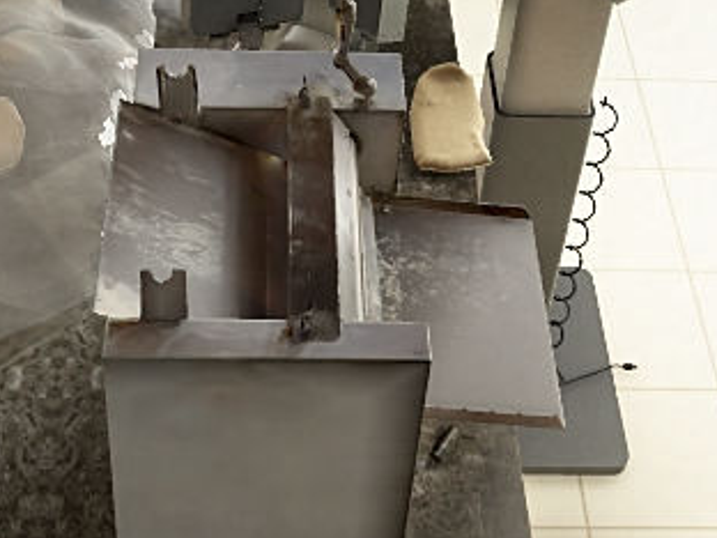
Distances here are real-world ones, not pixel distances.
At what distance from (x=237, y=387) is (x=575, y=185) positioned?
1112 mm

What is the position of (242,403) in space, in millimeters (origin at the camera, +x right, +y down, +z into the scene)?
(-112, 129, 1452)

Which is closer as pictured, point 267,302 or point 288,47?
point 267,302

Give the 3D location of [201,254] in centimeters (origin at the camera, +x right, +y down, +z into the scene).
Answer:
(-16.3, -1.6, 154.1)

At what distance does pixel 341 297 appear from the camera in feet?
4.804

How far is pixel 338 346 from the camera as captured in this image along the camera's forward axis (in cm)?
142.1

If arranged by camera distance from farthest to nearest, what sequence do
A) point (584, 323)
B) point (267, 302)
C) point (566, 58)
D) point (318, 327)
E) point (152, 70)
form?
point (584, 323) > point (566, 58) > point (152, 70) > point (267, 302) > point (318, 327)

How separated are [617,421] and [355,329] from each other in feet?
4.776

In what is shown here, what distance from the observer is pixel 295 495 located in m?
1.569

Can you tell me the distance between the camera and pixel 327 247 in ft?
4.938

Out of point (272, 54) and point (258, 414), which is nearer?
point (258, 414)

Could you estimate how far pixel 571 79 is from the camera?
7.372 feet

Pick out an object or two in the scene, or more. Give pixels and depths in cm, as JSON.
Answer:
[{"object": "grey dough roller machine", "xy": [315, 256], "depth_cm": 149.6}, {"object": "large clear plastic bag", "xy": [24, 104], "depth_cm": 198.7}, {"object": "beige dough", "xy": [442, 141], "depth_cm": 215.1}]

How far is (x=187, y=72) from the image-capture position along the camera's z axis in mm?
1591

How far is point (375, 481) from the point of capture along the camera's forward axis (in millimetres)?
1556

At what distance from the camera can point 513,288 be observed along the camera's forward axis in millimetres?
1705

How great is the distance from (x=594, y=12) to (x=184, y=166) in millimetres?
806

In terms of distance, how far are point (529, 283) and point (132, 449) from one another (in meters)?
0.501
